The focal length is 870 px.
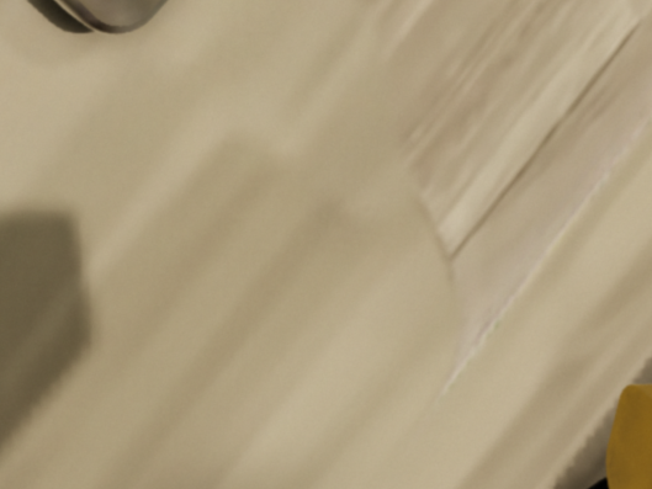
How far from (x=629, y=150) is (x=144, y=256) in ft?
0.529

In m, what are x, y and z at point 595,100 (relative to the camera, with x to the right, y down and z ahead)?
(0.077, -0.041, 0.250)

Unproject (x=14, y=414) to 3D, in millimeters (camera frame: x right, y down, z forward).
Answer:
(-67, 37, 185)

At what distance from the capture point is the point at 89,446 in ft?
0.659

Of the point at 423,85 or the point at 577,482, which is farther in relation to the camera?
the point at 577,482

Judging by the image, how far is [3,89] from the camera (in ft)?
0.499

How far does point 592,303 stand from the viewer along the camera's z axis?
300 millimetres

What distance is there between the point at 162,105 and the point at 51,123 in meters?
0.022

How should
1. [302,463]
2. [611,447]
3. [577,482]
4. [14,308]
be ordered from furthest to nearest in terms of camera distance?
[577,482] → [302,463] → [14,308] → [611,447]

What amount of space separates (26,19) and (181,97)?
35 mm

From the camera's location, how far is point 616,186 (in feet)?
0.907

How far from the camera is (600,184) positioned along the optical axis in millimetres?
271

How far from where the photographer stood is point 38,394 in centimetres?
18.6

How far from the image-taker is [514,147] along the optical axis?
23.9 cm

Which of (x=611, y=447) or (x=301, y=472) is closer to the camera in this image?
(x=611, y=447)

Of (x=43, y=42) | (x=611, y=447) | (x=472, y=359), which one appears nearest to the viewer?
(x=611, y=447)

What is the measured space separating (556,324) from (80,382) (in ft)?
0.548

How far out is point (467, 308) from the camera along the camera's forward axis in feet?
0.855

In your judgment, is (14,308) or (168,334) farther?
(168,334)

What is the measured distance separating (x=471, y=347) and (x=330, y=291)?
2.67 inches

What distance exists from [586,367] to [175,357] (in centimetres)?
17.5

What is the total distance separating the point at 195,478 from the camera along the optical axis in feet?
0.743

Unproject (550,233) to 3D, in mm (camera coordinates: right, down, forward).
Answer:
(69, -3, 267)
